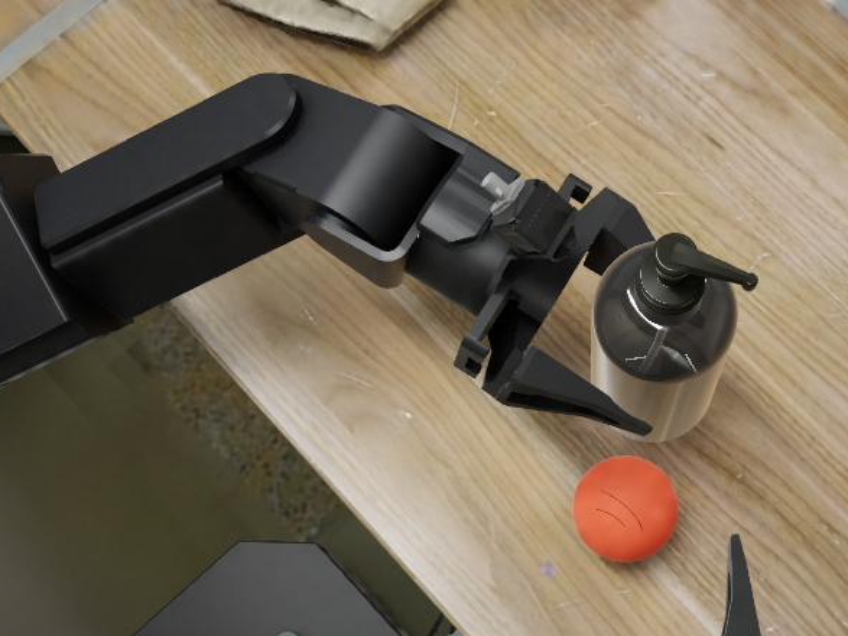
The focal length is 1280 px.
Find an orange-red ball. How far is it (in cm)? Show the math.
Position in the image: (626, 502)
Endpoints: (587, 471), (662, 546)
Span in pixels = √((662 − 587)² + (546 − 471)²) = 106 px
Real span ≈ 6.0 cm
Depth = focal length × real span ÷ span in pixels = 1280 × 6.0 ÷ 106 = 72.5 cm
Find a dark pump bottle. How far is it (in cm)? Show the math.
Position in the image: (666, 382)
Endpoints: (591, 310), (725, 363)
Span in pixels = √((725 − 591)² + (363 − 310)²) = 144 px
Real span ≈ 6.5 cm
Depth = focal length × real span ÷ span in pixels = 1280 × 6.5 ÷ 144 = 57.8 cm
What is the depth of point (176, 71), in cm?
85.1
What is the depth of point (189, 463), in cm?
167.8
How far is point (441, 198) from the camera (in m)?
0.606
